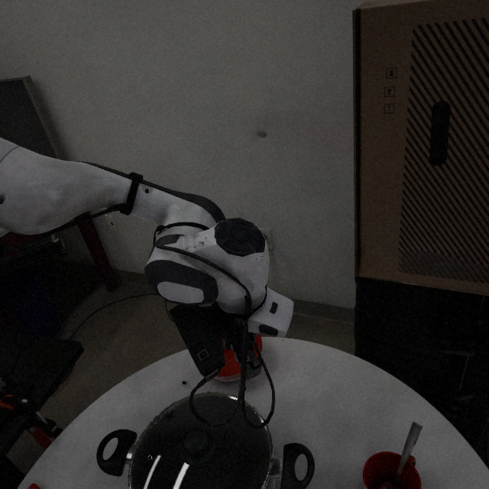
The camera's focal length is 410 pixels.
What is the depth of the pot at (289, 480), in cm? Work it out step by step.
True size ≈ 7.1 cm
Edge pixels: (272, 466), (314, 466)
Size in pixels = 314 - 272 = 42 px
Distance = focal length * true size / size in pixels = 410 * 7.1 / 42 = 69.3 cm
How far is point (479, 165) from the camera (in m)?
0.633
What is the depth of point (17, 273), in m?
2.213
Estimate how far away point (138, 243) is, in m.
2.312
